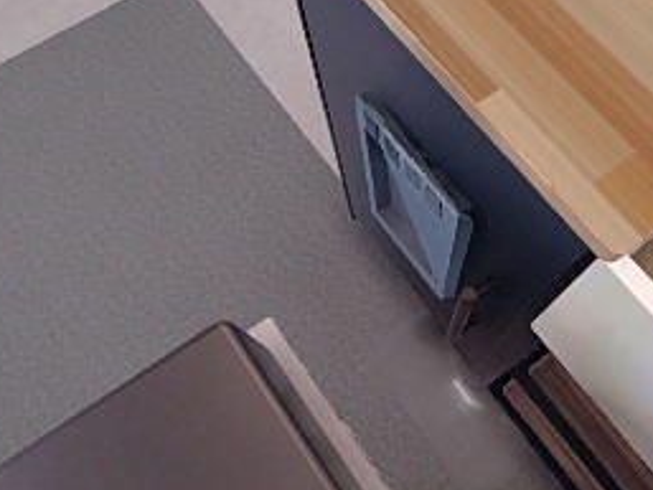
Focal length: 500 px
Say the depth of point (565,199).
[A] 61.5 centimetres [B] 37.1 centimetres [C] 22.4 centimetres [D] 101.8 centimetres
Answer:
C
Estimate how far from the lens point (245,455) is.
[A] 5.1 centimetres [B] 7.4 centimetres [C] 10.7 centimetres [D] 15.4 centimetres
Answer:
D
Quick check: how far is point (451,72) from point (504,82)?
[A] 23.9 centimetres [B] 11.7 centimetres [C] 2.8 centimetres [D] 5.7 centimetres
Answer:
C
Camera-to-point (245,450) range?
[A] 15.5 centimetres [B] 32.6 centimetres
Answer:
A
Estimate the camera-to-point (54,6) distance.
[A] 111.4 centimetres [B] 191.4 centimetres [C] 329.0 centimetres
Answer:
A
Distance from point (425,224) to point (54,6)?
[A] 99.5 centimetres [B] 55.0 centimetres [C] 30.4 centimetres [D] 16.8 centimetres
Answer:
A
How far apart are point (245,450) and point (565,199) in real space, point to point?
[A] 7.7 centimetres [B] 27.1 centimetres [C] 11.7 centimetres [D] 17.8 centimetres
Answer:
D
